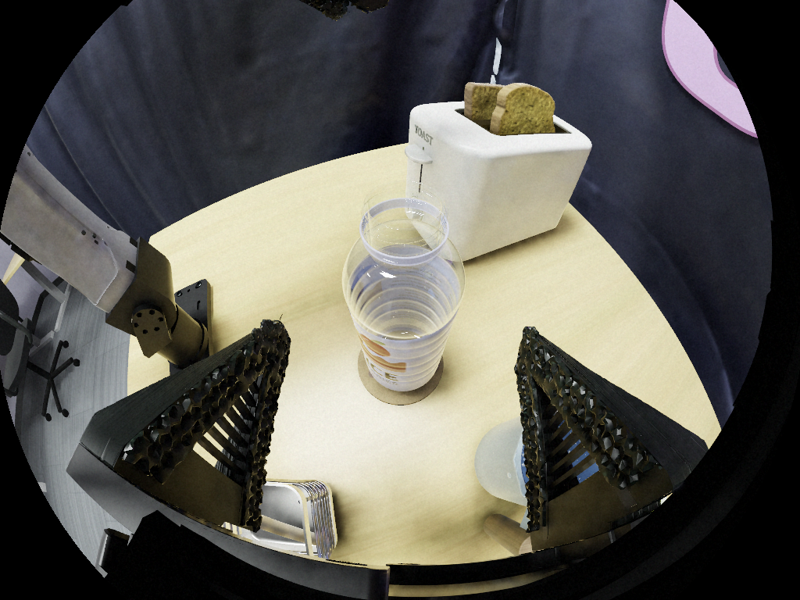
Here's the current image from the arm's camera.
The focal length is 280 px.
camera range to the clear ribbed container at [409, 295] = 13.4 centimetres
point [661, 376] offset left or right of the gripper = right by 36.9 centimetres
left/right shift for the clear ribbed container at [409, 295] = right by 0.3 centimetres
